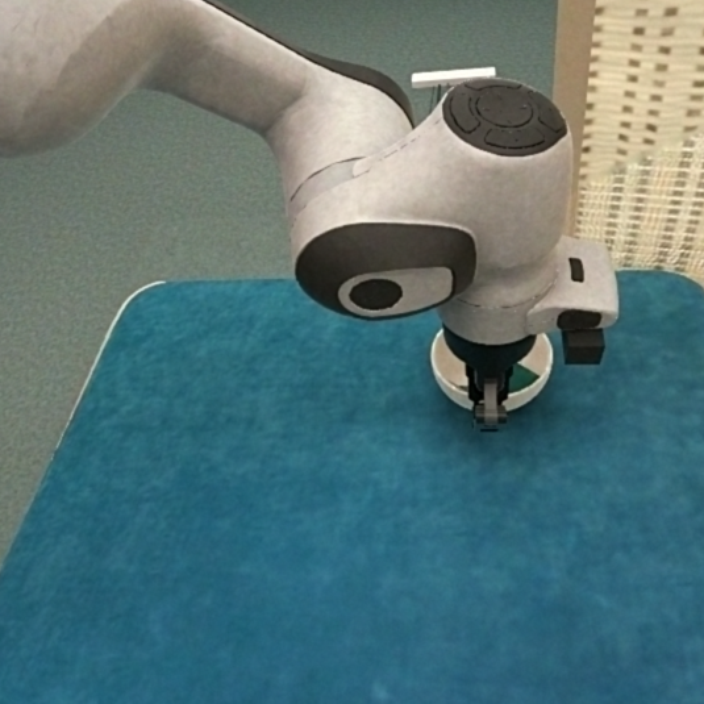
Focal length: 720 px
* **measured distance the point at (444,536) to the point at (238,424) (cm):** 25.3
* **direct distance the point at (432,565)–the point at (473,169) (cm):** 38.2
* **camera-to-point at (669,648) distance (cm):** 56.8
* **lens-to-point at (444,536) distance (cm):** 65.7
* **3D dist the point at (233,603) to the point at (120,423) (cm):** 26.2
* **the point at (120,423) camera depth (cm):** 80.2
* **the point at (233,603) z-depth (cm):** 64.3
